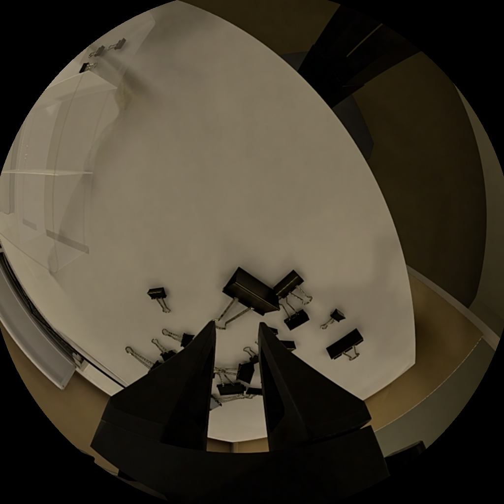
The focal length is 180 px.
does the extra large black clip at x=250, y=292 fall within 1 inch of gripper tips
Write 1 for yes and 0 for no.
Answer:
0
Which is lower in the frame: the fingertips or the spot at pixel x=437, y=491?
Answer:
The spot at pixel x=437, y=491 is lower in the frame.
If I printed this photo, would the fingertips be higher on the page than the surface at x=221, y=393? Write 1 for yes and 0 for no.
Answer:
1.
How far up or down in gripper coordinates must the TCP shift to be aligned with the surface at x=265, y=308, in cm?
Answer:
Move the gripper 3.3 centimetres down.
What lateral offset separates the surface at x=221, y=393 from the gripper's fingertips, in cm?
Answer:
Looks like 3.9 centimetres left.
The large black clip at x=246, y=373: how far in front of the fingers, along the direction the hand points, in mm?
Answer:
60 millimetres more.
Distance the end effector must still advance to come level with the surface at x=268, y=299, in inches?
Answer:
The surface at x=268, y=299: 2.2 inches.
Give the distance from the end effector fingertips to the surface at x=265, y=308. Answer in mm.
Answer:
About 71 millimetres from the surface at x=265, y=308.
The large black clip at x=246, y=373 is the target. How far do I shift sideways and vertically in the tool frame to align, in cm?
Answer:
You'd move 0.4 centimetres right and 15.8 centimetres down.
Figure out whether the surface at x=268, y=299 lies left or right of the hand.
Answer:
I'd say right.
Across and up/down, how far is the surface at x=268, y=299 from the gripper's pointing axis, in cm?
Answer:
It's 2.8 centimetres right and 1.9 centimetres down.
